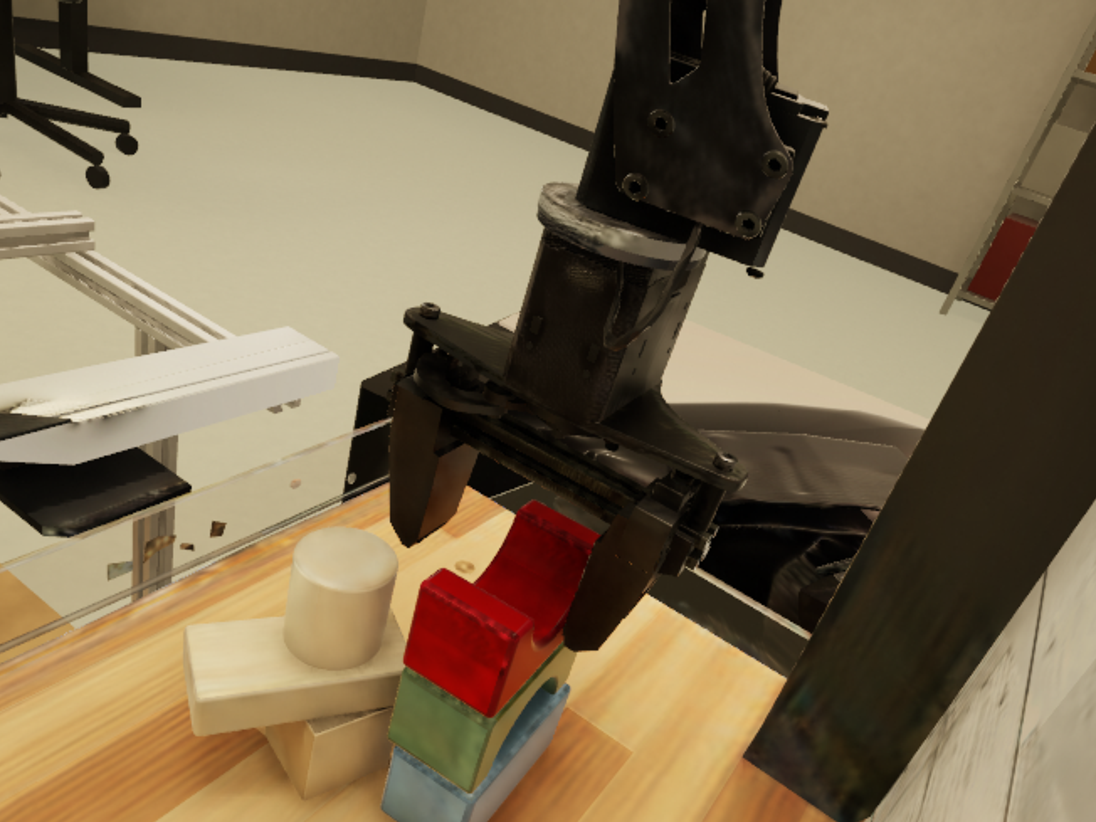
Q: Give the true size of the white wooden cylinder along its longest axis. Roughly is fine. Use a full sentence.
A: The estimate for the length of the white wooden cylinder is 4 centimetres.
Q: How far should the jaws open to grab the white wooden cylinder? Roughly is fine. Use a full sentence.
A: The span of the white wooden cylinder from edge to edge is 3 centimetres.
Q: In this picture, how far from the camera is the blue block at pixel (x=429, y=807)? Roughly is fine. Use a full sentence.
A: In this image, the depth of the blue block at pixel (x=429, y=807) is roughly 24 centimetres.
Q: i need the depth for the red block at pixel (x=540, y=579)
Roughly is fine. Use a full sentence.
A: The photo places the red block at pixel (x=540, y=579) at a depth of 25 centimetres.
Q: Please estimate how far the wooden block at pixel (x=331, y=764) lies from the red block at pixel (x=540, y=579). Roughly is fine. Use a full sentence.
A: The segment joining the wooden block at pixel (x=331, y=764) and the red block at pixel (x=540, y=579) has a length of 8 centimetres.
